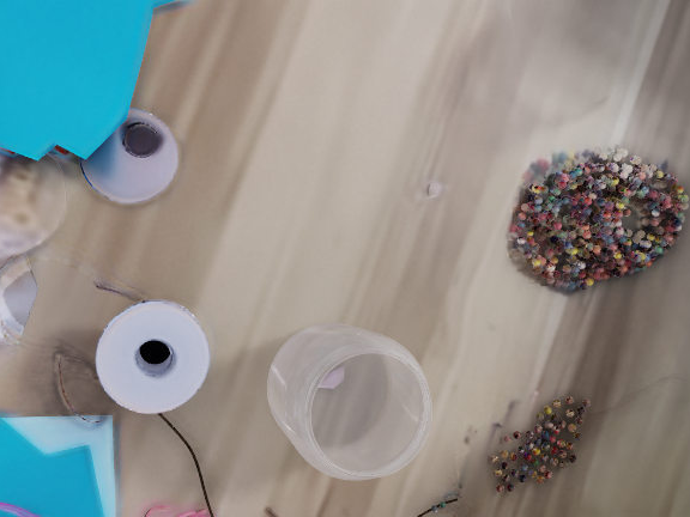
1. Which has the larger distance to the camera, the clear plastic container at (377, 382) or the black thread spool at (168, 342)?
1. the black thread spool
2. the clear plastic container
2
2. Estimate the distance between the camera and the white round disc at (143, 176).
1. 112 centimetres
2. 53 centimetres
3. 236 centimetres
2
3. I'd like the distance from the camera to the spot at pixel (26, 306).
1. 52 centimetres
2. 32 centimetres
1
